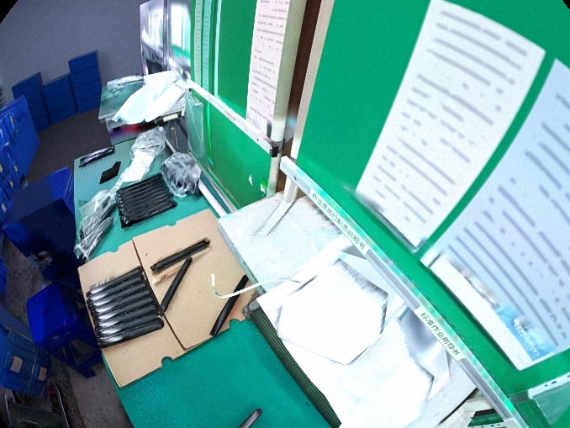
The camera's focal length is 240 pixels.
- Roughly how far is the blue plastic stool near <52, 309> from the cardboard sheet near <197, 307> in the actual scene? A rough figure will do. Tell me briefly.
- About 95 cm.
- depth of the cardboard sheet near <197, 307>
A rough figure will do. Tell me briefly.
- Somewhere near 68 cm.
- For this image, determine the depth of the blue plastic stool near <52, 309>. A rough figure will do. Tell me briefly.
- Its depth is about 76 cm.
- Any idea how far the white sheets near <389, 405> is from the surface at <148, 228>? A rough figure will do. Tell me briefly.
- My estimate is 94 cm.
